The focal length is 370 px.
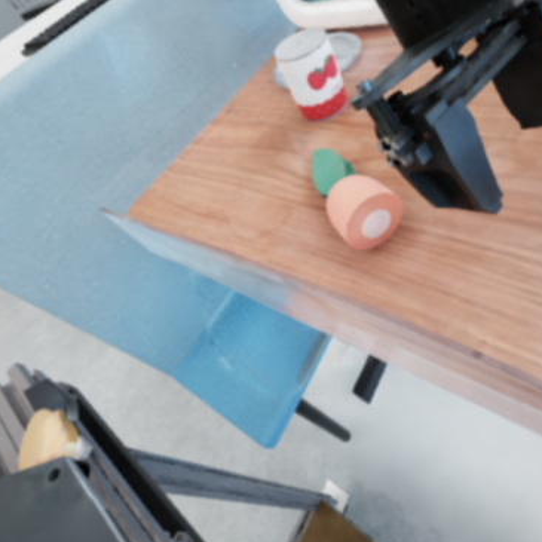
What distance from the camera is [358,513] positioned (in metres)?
0.770

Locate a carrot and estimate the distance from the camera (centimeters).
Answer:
[371,201], 18.8 centimeters

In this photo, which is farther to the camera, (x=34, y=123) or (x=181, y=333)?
(x=181, y=333)

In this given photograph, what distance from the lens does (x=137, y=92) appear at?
1.459ft

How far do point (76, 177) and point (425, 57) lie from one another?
1.385 ft

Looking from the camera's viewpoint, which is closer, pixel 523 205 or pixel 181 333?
pixel 523 205

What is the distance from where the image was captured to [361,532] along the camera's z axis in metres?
0.612

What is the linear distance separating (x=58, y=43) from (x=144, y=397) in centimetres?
94.5

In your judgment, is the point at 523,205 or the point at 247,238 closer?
the point at 523,205

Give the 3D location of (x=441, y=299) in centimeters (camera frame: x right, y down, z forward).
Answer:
(8.8, 1.2, 18.2)

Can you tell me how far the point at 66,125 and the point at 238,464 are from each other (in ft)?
2.578

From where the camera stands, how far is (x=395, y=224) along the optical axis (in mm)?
207

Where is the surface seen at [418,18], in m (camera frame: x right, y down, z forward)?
(0.050, -0.086, 0.107)

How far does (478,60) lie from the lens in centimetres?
11.6

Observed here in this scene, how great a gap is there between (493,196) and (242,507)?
0.914 metres

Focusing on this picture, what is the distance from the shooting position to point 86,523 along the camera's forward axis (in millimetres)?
167

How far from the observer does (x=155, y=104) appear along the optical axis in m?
0.460

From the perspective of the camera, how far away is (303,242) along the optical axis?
241 mm
